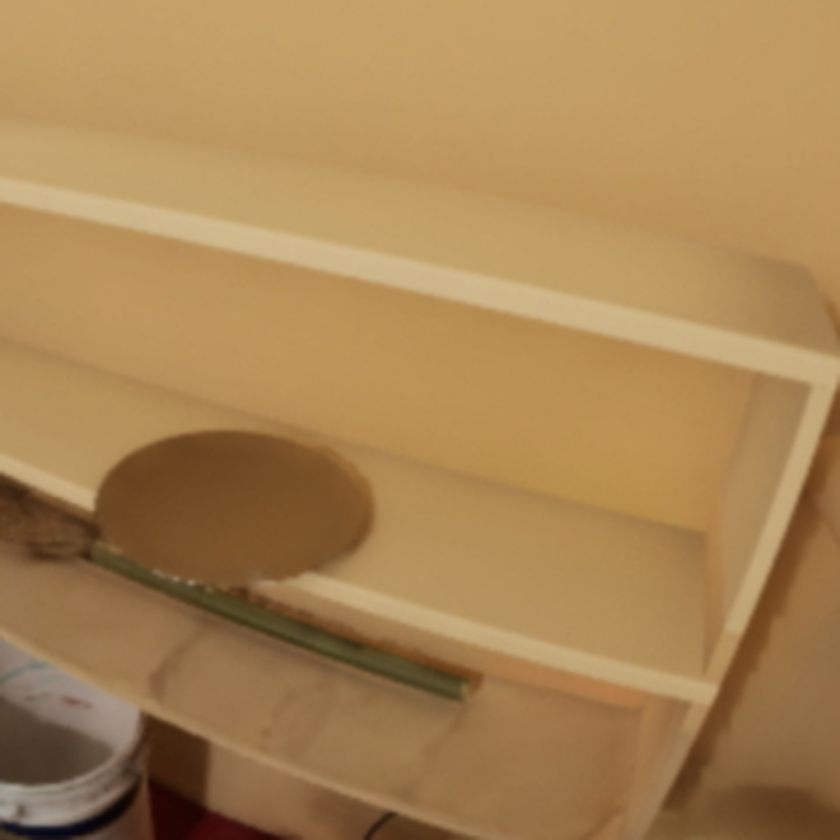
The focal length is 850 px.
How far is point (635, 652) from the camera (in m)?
0.67
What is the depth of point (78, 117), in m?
0.91
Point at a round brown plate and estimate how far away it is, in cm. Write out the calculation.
Location: (302, 519)
Endpoints: (95, 509), (363, 509)
Size in pixels = 363 - 95 = 268 px
Real size ~ 25.4 cm
Depth = focal length * real size / size in pixels = 850 * 25.4 / 268 = 80.6 cm
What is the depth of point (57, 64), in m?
0.89
